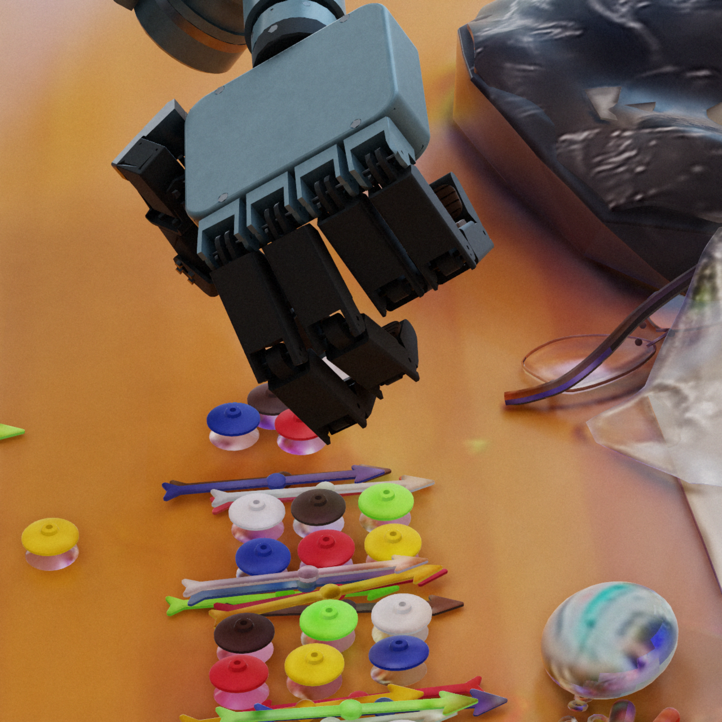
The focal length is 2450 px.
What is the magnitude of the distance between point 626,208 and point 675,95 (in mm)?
100

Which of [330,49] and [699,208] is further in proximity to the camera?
[699,208]

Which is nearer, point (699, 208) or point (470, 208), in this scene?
point (470, 208)

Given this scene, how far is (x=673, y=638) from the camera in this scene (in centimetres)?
97.1

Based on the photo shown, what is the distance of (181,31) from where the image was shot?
1.244 metres

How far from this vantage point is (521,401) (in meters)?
1.141

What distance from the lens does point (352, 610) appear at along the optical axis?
1007 millimetres

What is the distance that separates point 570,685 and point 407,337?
7.41 inches

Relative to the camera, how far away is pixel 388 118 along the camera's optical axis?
1.019 meters

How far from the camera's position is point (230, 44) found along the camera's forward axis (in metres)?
1.253

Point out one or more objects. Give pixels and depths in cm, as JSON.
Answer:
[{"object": "red plastic disc", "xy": [241, 690], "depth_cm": 96.4}, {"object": "green plastic disc", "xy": [333, 625], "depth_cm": 99.7}, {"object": "clear eyeglasses", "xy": [607, 364], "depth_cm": 116.2}, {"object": "blue arrow stick", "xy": [360, 474], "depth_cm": 109.3}, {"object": "blue white ball", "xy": [629, 626], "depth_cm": 96.6}]

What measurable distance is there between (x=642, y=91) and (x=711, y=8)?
2.86 inches

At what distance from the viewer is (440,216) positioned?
1.017 metres

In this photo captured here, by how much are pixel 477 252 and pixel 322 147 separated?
8.0cm

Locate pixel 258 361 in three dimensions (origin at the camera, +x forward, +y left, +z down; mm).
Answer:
(1034, 43, 0)

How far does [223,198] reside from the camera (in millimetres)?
1045

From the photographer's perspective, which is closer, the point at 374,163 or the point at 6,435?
the point at 374,163

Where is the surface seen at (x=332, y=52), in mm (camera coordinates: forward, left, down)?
(1074, 12, -135)
